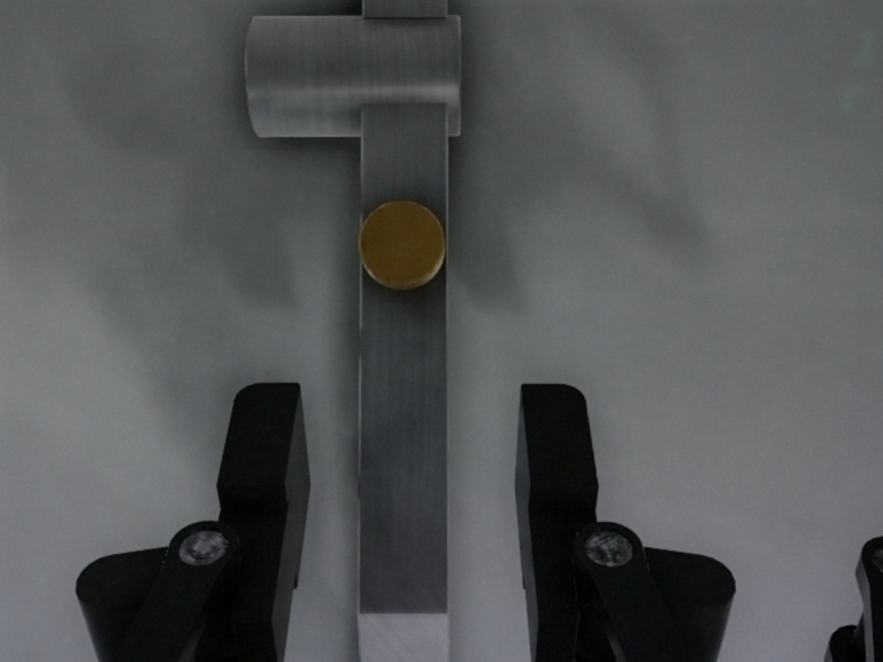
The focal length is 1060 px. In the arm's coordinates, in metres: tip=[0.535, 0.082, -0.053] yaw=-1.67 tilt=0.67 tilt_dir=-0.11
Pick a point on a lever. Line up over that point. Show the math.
Lever: pixel (404, 190)
Where the gripper would land: (412, 442)
Gap right in the image ≈ -0.001 m
Gap up in the image ≈ 0.034 m
Image right, in the arm's axes = (cos(yaw), sin(yaw)) = (cos(-1.67), sin(-1.67)) = (-0.099, -0.995)
Image up, in the arm's axes = (-sin(yaw), cos(yaw)) = (0.995, -0.099)
Move = gap right × image right + gap up × image up = -0.001 × (-0.099, -0.995) + 0.034 × (0.995, -0.099) = (0.034, -0.002) m
New position = tip + move = (0.535, 0.082) + (0.034, -0.002) = (0.569, 0.080) m
Length of the move = √(0.034² + (-0.002)²) = 0.034 m
Lined up already (within 0.02 m)? 0.034 ≥ 0.02, so no
